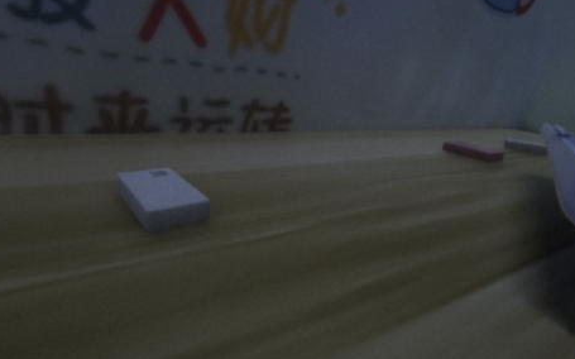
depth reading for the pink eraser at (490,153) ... 27 centimeters
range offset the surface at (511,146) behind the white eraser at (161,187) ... 22 centimeters
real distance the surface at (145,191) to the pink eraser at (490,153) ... 27 centimeters
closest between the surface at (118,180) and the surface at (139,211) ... the surface at (139,211)
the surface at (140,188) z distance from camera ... 12 centimeters
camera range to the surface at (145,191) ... 12 centimeters
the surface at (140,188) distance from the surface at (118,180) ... 2 centimeters
